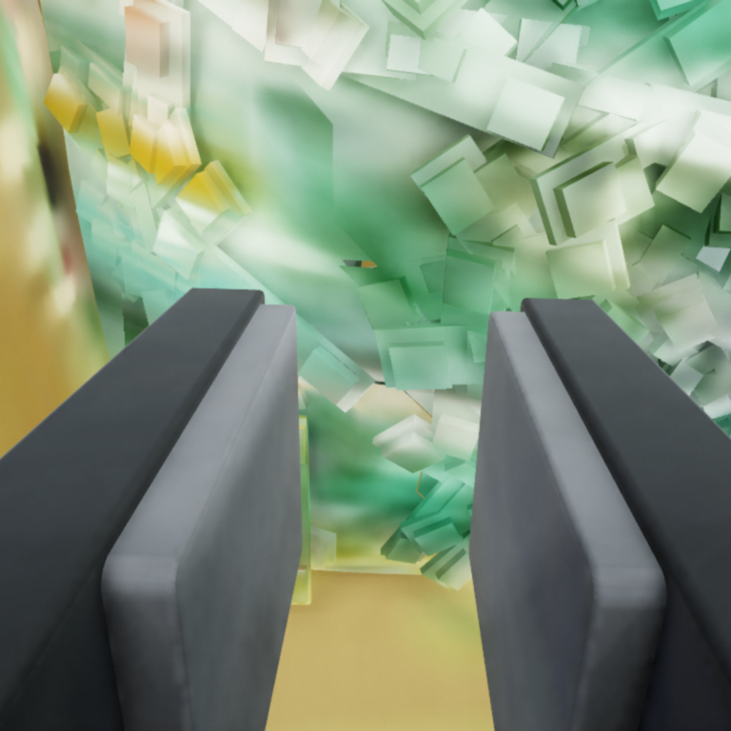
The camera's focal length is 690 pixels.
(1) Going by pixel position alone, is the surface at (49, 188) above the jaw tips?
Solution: yes
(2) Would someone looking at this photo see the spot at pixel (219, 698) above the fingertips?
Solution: no
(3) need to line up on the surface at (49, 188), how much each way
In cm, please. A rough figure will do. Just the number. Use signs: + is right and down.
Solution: [-6, -1]
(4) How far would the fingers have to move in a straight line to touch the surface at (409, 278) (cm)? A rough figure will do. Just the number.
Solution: 4
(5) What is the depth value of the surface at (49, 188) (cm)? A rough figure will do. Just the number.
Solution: 13
